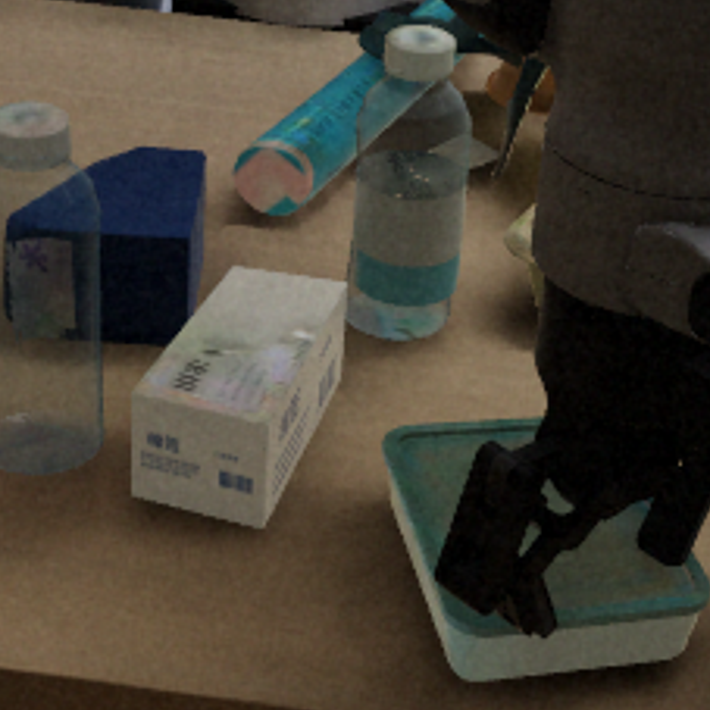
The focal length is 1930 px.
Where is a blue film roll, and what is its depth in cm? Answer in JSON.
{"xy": [273, 176], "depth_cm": 108.0}
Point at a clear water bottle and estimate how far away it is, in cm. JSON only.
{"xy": [29, 207], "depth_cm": 78.8}
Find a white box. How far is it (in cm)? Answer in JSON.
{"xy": [245, 411], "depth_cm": 82.6}
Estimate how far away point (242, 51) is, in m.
1.29
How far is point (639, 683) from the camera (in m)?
0.78
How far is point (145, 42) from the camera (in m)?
1.30
